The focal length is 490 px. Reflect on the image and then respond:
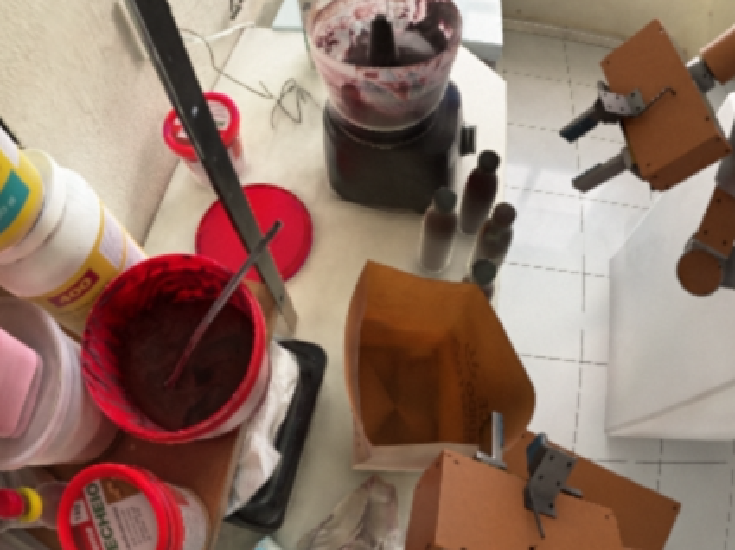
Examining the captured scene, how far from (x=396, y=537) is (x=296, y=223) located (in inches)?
19.91

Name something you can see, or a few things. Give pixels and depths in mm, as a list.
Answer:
- red lidded tub (189,547): 427 mm

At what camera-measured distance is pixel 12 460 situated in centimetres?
35.8

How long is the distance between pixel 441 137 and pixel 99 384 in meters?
0.563

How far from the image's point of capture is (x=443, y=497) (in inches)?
11.20

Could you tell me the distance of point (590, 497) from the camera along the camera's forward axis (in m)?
1.114

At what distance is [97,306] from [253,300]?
17.5cm

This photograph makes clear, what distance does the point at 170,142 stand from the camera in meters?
0.727

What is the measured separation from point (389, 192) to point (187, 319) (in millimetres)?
378

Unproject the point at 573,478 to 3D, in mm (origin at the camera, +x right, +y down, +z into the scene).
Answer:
(538, 536, 1139)

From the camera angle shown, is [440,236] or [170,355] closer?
[170,355]

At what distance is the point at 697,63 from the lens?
14.22 inches

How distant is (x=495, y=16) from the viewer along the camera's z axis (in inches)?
39.32

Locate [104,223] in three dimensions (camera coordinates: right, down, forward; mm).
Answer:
(-275, -49, 462)

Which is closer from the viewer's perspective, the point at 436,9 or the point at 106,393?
the point at 106,393

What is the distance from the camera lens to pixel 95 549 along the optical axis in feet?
1.218

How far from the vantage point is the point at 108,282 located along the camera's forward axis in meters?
0.483

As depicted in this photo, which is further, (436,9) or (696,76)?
(436,9)
